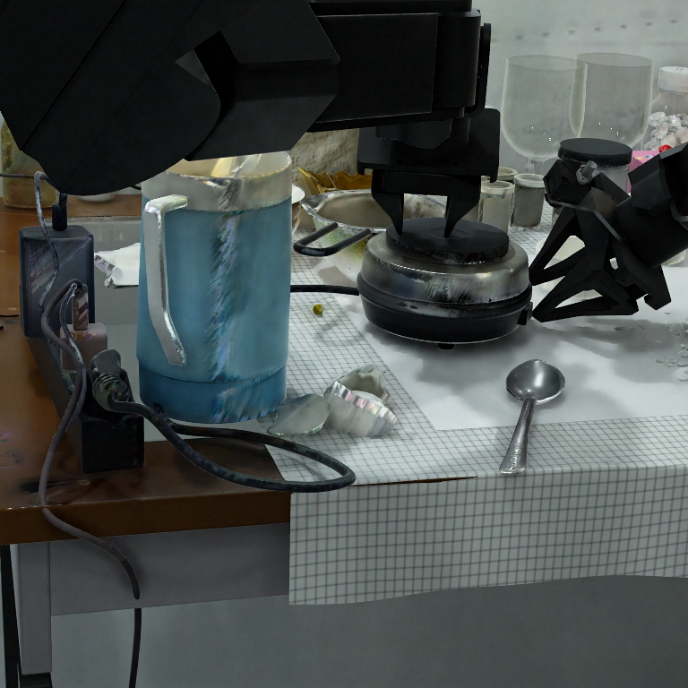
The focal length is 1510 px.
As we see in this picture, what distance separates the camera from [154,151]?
32.13 inches

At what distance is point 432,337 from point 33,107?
45.0cm

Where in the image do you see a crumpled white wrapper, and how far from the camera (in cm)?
[366, 392], 101.2 cm

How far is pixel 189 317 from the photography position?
3.230 feet

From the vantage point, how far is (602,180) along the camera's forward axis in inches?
46.38

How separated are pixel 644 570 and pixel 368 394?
0.714ft

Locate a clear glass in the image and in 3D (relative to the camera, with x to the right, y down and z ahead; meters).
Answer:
(551, 87), at (0.208, -0.258, 1.515)

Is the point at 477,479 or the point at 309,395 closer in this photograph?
the point at 477,479

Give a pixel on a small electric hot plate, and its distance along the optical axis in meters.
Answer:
(477, 301), 1.135 meters

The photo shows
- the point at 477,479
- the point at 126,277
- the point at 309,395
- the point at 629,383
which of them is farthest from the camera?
the point at 126,277

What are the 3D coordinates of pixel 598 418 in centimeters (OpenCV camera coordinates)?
(17.7, 5.2, 104.8)

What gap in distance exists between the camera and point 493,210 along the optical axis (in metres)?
1.432

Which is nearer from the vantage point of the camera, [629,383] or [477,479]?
[477,479]

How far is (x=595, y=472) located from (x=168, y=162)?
0.347 meters

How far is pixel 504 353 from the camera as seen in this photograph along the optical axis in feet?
3.805

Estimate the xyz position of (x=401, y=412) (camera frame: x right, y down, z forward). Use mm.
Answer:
(40, 47, 1044)

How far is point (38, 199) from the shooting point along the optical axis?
97.8 centimetres

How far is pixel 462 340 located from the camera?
3.767ft

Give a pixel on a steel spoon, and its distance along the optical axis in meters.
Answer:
(541,382), 1.091 meters

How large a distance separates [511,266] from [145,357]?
0.987 feet

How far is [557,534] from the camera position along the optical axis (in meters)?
0.984
